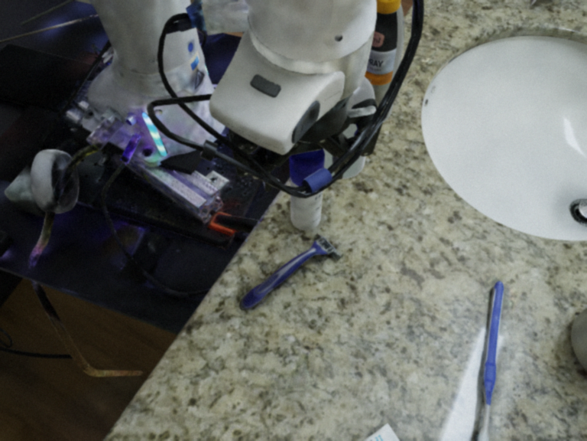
(1) Pick the nearer of pixel <237, 64> and the blue toothbrush at <497, 305>.
Options: the blue toothbrush at <497, 305> | pixel <237, 64>
Solution: pixel <237, 64>
(2) Between pixel <237, 64> and pixel <14, 328>, what's the distance?
Options: 18.6in | 54.9in | 26.7in | 38.3in
Solution: 54.9in
(3) What's the length of the vector from the blue toothbrush at <497, 305> to pixel <272, 50>?
Options: 23.8in | 14.1in
Solution: 14.1in
(4) Find the distance between the razor at <320, 242> and the camera.
Options: 10.6in | 15.0in | 21.2in | 30.0in
Solution: 21.2in
(5) Can you measure pixel <49, 360> to the razor at <320, 242>?
Options: 45.0in | 86.0in
Solution: 45.0in
(6) Tell me the distance from the viewpoint to pixel <282, 110>.
Options: 12.3in | 19.9in
Solution: 12.3in
